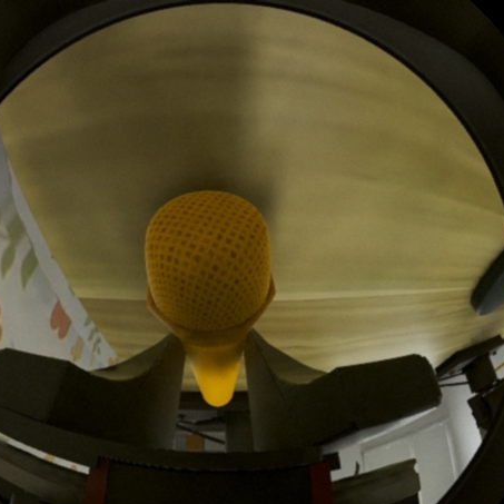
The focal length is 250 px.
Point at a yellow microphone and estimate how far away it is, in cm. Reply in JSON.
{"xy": [234, 288], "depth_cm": 7.1}
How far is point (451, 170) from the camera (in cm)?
8.1
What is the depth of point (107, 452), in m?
0.024
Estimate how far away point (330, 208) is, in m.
0.103
